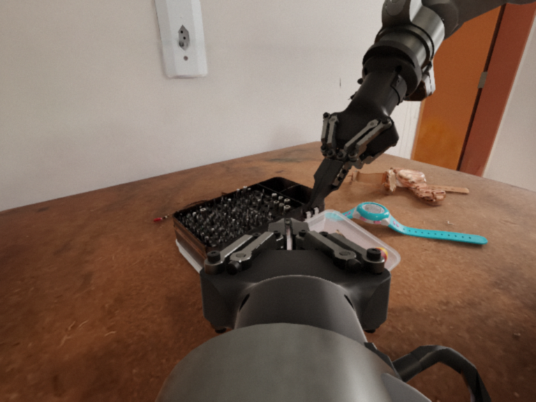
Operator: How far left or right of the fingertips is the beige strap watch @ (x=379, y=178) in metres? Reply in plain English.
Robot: Approximately 0.147 metres to the right.
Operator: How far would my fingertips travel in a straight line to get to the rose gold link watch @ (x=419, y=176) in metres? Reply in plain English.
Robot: 0.289 metres in a straight line.
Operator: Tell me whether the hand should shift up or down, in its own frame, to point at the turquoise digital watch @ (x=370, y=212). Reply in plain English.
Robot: Move down.
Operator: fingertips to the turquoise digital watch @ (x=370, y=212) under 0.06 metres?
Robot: nope
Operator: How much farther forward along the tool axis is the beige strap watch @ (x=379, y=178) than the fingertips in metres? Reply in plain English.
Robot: 0.179 metres or so.
